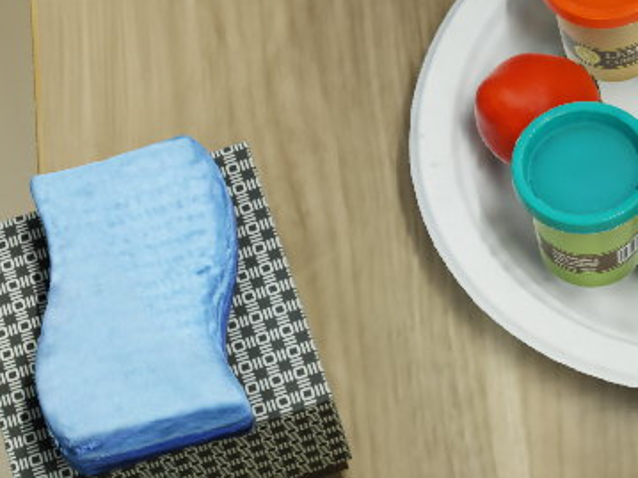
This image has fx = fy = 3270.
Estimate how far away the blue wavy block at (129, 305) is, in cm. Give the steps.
Physical size ≈ 6.5 cm
Edge pixels: (44, 313), (232, 297)
Size in the image = √((232 − 44)² + (313 − 297)²) = 189 px
Depth = focal length × physical size / size in the image = 3270 × 6.5 / 189 = 112.5 cm
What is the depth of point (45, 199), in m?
1.134
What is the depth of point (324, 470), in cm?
114.8
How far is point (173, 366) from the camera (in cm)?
109.1
